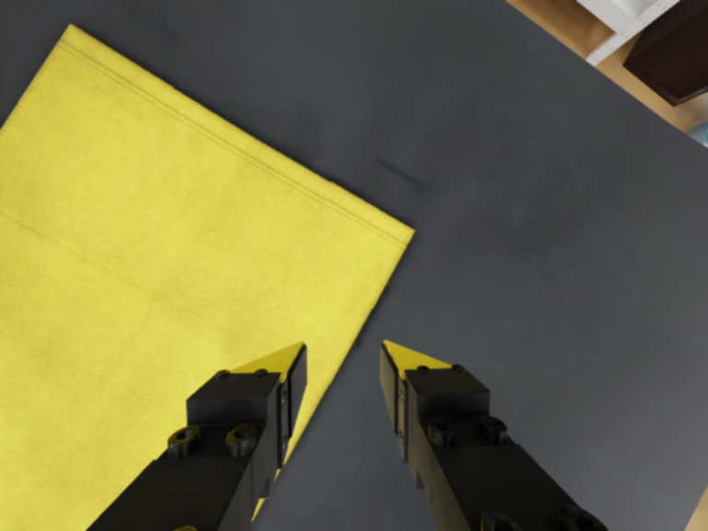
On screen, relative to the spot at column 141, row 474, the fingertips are higher.
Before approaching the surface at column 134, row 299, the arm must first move 15.7 cm left and 1.9 cm up.
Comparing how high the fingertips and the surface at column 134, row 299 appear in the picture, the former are lower.
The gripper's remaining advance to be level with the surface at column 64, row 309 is 7.1 cm.
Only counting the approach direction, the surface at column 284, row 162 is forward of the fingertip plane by 8.0 cm.
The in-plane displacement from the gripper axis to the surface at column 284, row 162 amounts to 4.6 cm left and 12.5 cm up.
